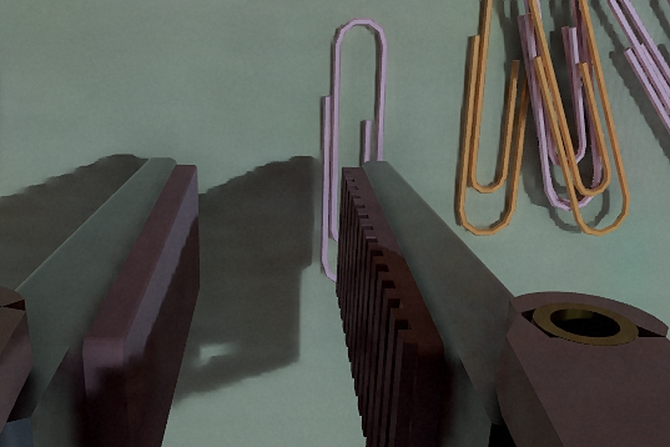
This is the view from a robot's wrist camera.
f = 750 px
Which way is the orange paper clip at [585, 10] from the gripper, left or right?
Right.
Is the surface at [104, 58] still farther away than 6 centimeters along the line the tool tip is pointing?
No.
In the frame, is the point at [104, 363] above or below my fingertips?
Below.
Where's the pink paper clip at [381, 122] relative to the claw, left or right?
Right.
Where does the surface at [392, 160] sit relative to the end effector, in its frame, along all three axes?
2.2 centimeters right; 0.5 centimeters up; 2.6 centimeters forward.
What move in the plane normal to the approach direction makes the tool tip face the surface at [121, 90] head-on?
2.5 centimeters left; 1.7 centimeters up.
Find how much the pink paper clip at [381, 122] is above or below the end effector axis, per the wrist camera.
1.2 centimeters up.
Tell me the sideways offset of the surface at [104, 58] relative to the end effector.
2.8 centimeters left.
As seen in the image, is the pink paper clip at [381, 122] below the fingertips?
No.
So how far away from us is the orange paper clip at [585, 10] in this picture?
11.6 centimeters.
